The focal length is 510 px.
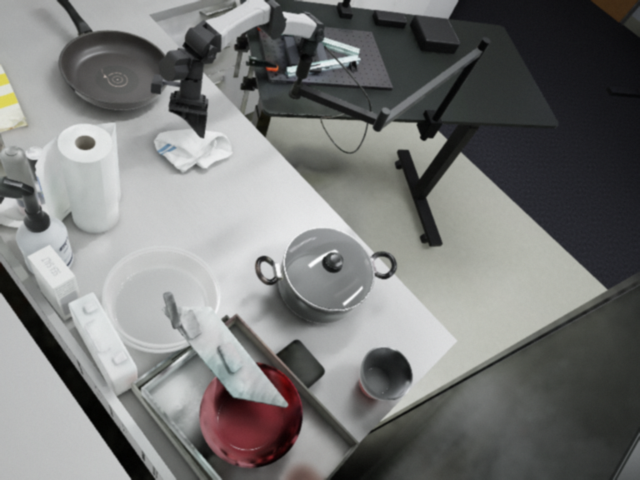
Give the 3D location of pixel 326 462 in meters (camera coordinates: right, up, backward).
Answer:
(0.013, -0.481, -1.105)

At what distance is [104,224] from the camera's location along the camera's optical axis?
1285 millimetres

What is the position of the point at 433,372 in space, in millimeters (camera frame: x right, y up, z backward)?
(533, -619, -2402)

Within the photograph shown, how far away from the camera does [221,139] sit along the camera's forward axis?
1.524 metres

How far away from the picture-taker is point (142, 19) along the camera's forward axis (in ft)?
5.732

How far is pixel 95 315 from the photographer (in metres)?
1.072

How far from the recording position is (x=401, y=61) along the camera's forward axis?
196.6 cm

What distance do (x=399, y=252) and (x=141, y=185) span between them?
1.604m

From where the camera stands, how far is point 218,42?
1311 mm

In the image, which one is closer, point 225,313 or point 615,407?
point 615,407

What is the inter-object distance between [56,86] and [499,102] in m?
1.560

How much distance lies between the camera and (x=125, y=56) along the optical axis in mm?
1634

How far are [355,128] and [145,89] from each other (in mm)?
1707

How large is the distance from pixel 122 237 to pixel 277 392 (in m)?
0.575

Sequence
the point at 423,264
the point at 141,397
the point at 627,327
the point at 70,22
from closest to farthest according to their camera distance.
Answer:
the point at 627,327, the point at 141,397, the point at 70,22, the point at 423,264

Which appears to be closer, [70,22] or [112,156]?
[112,156]

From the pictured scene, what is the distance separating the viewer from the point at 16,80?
147.6cm

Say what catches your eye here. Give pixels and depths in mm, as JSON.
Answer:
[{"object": "white cloth", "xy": [177, 142], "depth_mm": 1450}, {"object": "paper towel roll", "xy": [92, 176], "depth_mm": 1114}, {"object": "dark frying pan", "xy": [123, 70], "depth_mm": 1602}, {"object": "sea salt box", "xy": [62, 290], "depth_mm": 1062}, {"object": "small bowl", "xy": [379, 379], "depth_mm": 1285}]
